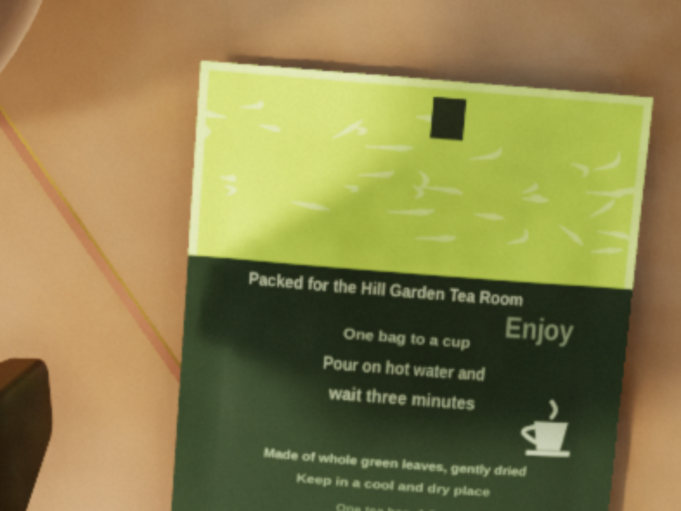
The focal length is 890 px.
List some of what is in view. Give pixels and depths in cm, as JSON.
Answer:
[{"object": "green packet", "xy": [363, 295], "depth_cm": 12.7}]

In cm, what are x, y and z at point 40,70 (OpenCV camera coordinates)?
(-4.3, -2.7, 12.8)

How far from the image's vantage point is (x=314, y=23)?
0.129m

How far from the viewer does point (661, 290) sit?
0.437 ft

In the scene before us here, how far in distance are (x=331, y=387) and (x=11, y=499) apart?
4.7 centimetres

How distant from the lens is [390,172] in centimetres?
12.6

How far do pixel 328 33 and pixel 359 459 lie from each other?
0.203 feet

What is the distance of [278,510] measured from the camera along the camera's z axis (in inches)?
5.13

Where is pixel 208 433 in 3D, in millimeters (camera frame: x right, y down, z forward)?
(-19, 26, 130)

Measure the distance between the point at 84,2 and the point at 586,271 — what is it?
0.082m

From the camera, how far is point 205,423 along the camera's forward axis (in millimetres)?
130

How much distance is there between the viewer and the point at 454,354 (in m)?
0.128

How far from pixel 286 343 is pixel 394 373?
16mm

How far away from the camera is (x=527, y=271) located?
0.418 feet

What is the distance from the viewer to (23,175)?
0.426 ft
